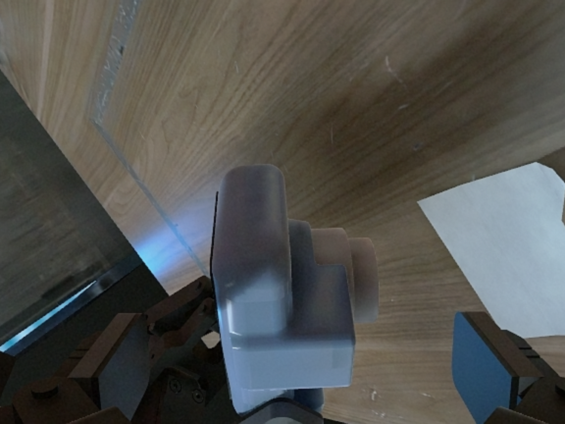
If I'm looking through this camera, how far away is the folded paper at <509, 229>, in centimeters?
27.9 cm
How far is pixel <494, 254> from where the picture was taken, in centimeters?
29.5 cm
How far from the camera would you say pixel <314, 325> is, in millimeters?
145 mm
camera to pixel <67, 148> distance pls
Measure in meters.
0.799 m
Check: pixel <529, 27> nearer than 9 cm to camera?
no
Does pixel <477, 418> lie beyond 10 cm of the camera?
yes
